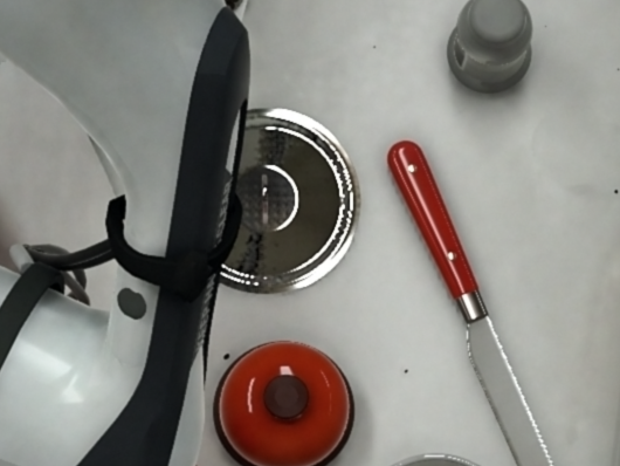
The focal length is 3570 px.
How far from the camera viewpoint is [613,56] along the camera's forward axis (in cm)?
185.4

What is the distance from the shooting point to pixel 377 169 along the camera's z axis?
1839mm

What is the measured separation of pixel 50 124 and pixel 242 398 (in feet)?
0.595

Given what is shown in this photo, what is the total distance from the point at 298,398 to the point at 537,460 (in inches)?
5.11

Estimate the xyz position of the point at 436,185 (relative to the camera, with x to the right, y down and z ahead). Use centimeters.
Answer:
(6.5, -2.4, 183.0)

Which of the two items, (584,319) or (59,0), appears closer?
(59,0)

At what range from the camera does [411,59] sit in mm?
1852

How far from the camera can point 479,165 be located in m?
1.840

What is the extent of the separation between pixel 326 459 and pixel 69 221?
180 mm

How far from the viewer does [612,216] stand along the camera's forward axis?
1.835m

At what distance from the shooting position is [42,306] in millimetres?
1499

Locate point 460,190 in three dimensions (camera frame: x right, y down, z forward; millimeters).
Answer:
(77, -22, 1837)

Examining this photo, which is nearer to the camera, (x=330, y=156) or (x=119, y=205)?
(x=119, y=205)

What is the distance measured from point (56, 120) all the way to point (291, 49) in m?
0.127

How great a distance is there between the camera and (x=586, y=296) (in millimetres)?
1825

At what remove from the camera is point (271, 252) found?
1825mm

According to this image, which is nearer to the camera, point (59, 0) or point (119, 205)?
point (59, 0)
